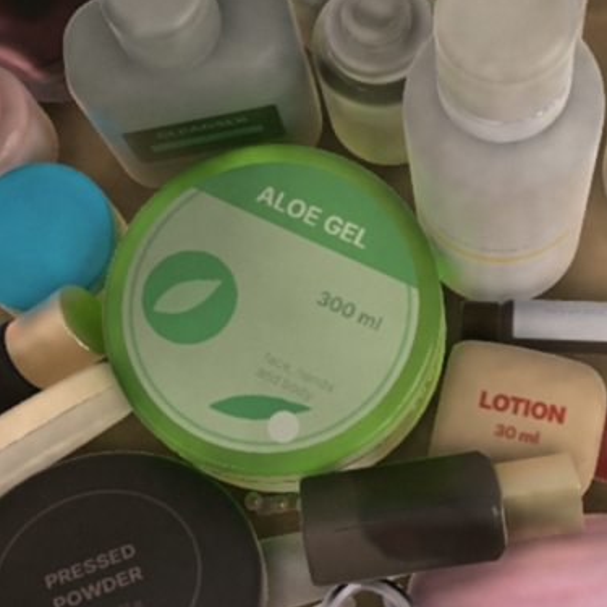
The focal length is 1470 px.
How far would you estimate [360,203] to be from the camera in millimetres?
426

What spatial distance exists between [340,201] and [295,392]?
58 millimetres

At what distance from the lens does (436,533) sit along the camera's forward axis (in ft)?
1.307

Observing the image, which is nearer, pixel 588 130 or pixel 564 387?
pixel 588 130

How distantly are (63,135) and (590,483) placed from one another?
206 millimetres

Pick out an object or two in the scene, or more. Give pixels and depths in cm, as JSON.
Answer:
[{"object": "black bottle", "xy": [356, 539], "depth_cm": 39.9}, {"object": "cream round compact", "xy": [41, 418], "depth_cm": 39.5}]

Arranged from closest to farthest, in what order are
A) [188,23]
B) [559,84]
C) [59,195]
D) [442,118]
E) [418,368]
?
1. [559,84]
2. [442,118]
3. [188,23]
4. [418,368]
5. [59,195]

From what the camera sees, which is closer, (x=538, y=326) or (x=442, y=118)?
(x=442, y=118)

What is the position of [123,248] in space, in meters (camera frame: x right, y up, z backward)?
(-0.053, 0.016, -0.432)

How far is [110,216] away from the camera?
45.0 centimetres

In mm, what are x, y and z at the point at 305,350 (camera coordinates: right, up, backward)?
(0, -13, -418)

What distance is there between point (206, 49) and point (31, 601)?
161mm

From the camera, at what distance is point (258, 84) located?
1.342 feet

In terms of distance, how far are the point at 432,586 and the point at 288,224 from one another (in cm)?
11.1

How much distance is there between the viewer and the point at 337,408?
412mm

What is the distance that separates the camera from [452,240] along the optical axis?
0.402m

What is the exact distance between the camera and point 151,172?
46.0 cm

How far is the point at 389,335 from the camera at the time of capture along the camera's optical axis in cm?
41.6
